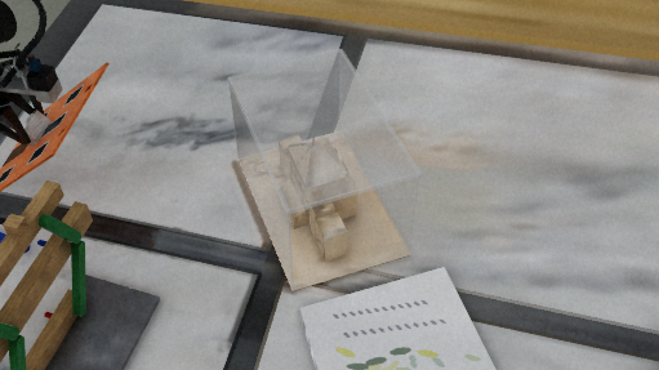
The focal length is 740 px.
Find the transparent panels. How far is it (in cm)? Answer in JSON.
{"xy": [342, 148], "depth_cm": 101.0}
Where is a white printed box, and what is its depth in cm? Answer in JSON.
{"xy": [405, 357], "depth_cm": 96.9}
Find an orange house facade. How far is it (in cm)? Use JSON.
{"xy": [59, 116], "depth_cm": 110.7}
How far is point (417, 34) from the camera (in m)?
1.46
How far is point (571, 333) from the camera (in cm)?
100.4
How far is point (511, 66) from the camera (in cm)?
137.7
